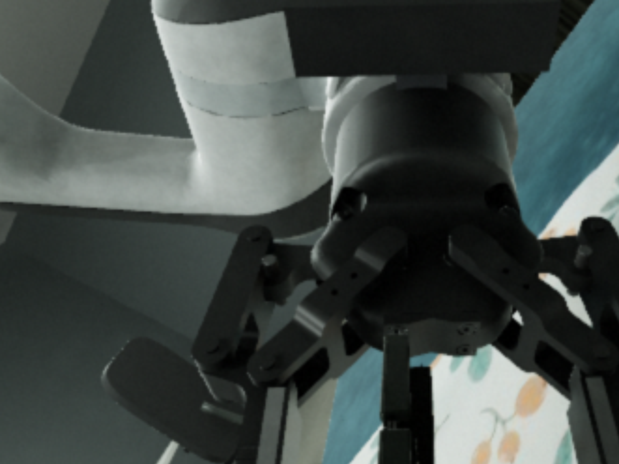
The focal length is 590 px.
line length the surface at 526,57 to the surface at 259,115 (centimetres) = 15.9
the surface at 427,45-to-surface at 303,223 depth gap (centimetres) = 17.5
the surface at 195,122 distance from lens (centimetres) = 34.6
the surface at 612,53 or the surface at 485,184 farther away = surface at 612,53
the surface at 526,57 observed depth (centimetres) = 19.7
camera-to-surface at 259,115 distance (centimetres) = 32.2
Euclidean distance the surface at 303,223 to the surface at 485,184 (centimetres) = 17.8
